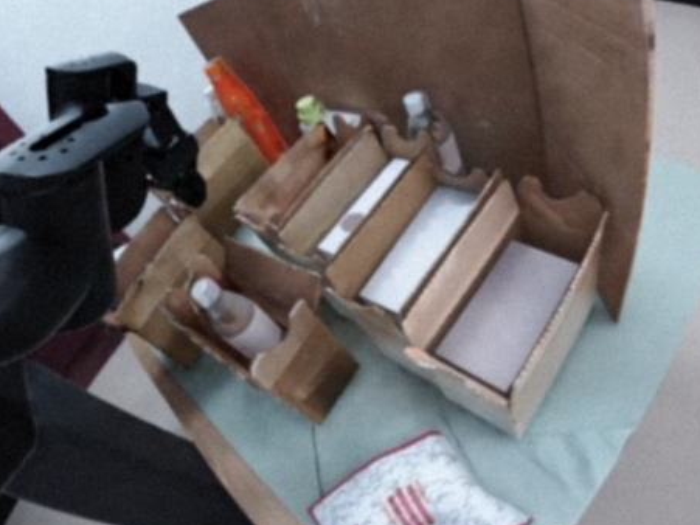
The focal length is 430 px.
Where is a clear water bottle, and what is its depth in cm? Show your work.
Position in the image: (249, 322)
Endpoints: (218, 334), (249, 300)
Size in the image = √((249 − 218)² + (334 − 300)²) = 46 px
True size ≈ 5.9 cm
Distance from the camera = focal length × true size / size in the image = 430 × 5.9 / 46 = 55.2 cm
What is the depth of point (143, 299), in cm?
62.5
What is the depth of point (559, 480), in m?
0.429
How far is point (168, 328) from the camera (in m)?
0.677
